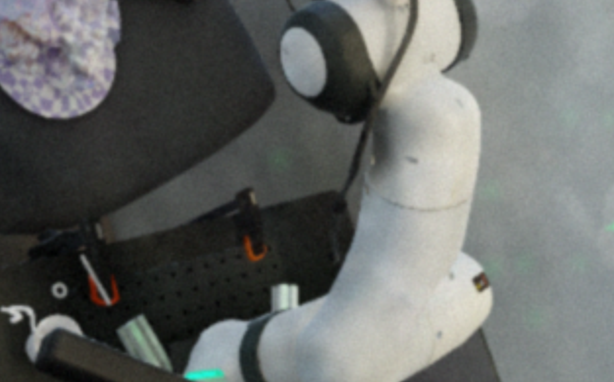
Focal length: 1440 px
Note to self: check how much farther the surface at 562,183 is from the camera than the surface at 363,32. Use centimeters. Leave out the unit. Answer: 50
What distance separates the surface at 248,149 from the camera? Use centimeters. Leave out the unit. Answer: 238
Checking: how far is the patterned cloth at 73,32 from the surface at 363,32? Use centimeters. Leave out the unit. Answer: 68
